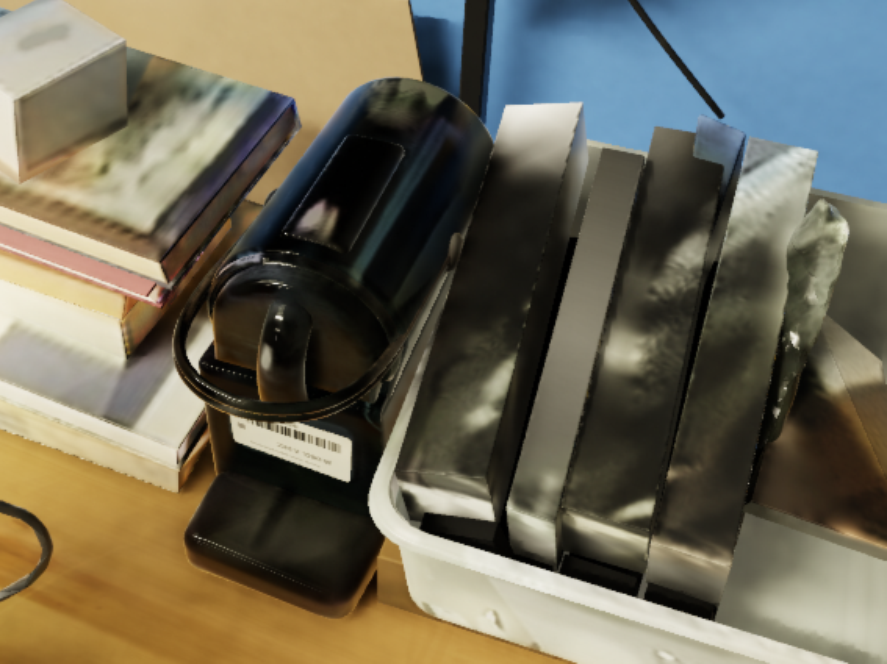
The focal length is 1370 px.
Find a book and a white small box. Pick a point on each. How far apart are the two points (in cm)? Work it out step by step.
Book: pixel (222, 142), depth ≈ 85.0 cm
White small box: pixel (17, 102), depth ≈ 78.3 cm
Difference in the image plane ≈ 11.5 cm
Depth difference = 85.0 − 78.3 = 6.7 cm
Distance = √(difference in the image plane² + depth difference²) = √(11.5² + 6.7²) = 13.3 cm
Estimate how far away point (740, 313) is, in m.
0.72
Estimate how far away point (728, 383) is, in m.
0.70
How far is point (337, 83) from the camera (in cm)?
119.3
